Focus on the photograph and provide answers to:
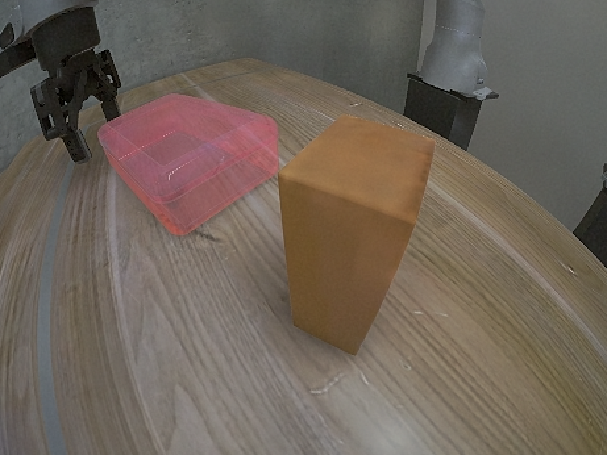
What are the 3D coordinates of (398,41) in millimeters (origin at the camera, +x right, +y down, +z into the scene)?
(423, -828, 956)

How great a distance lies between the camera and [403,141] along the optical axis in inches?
3.44

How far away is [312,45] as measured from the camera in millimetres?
802

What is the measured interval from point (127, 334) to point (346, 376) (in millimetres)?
136

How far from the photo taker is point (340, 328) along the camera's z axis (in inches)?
4.59

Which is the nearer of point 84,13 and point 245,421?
point 245,421

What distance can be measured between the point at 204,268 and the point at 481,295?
191mm

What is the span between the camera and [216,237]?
0.195 m

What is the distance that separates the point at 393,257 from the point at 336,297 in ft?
0.121

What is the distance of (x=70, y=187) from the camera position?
0.846 ft

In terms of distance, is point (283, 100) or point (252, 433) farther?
point (283, 100)

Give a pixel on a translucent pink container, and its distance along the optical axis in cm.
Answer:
[217,163], 17.9 cm

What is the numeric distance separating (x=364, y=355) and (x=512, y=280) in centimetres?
13.2

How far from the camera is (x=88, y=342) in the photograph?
0.129m

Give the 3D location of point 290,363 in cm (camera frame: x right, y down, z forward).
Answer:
(-0.7, 7.2, 13.1)

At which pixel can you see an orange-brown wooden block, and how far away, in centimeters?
(368,200), 6.5 centimeters

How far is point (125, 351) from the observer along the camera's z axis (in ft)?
0.423

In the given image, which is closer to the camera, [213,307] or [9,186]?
[213,307]

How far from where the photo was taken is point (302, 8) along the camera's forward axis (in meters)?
0.690
